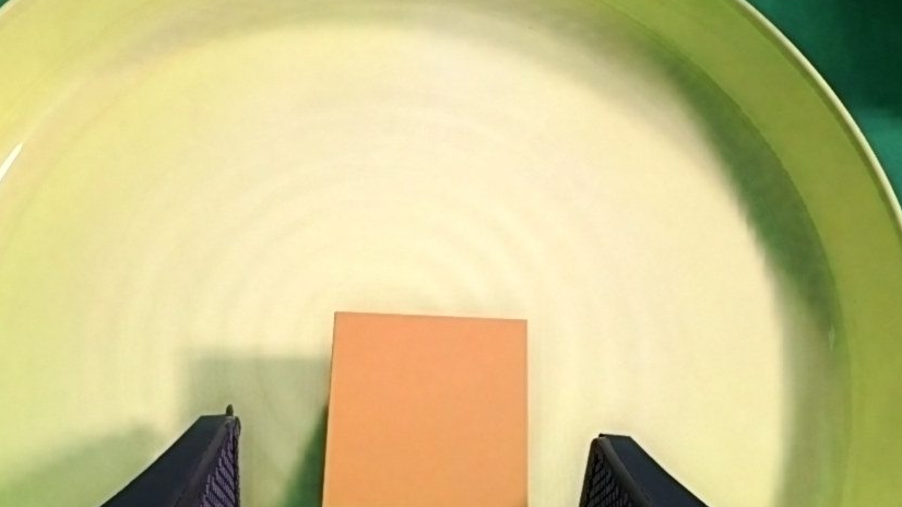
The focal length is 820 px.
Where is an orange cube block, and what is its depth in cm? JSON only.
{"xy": [405, 434], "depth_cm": 12.0}
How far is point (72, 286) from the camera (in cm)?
15.9
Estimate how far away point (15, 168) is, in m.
0.164
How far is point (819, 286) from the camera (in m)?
0.154
